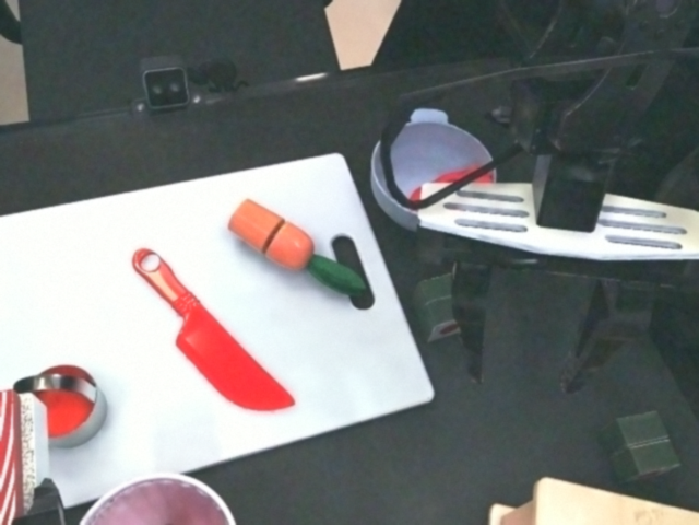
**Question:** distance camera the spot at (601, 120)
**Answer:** approximately 26.5 cm

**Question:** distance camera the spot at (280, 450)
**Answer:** approximately 50.7 cm

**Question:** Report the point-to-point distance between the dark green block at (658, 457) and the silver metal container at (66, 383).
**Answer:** approximately 44.9 cm

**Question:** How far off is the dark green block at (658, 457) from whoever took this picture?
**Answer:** approximately 49.5 cm

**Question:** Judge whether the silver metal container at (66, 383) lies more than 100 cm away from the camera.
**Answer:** no

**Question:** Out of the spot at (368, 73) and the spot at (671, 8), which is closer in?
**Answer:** the spot at (671, 8)

